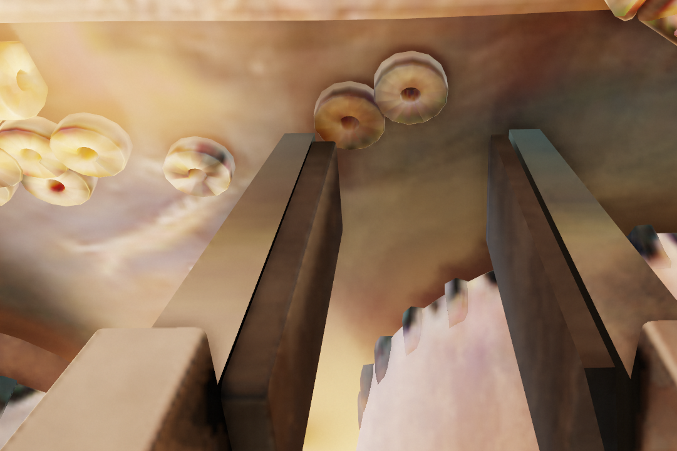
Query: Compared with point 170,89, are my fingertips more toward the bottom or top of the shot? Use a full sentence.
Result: The fingertips are nearer the bottom of the shot than point 170,89.
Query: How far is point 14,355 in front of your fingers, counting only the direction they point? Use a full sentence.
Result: The approach depth from the fingertips to point 14,355 is about 14 mm.
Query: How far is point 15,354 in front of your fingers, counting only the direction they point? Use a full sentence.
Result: The approach depth from the fingertips to point 15,354 is about 14 mm.
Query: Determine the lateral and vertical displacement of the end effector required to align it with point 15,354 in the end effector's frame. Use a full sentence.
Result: Aligning the claw with point 15,354 in the gripper's own frame takes 77 mm to the left and 44 mm down.
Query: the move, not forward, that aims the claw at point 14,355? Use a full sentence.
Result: The horizontal and vertical correction to target point 14,355 is 77 mm to the left and 44 mm down.
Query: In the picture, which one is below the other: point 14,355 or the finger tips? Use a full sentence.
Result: In the picture, point 14,355 is below the finger tips.
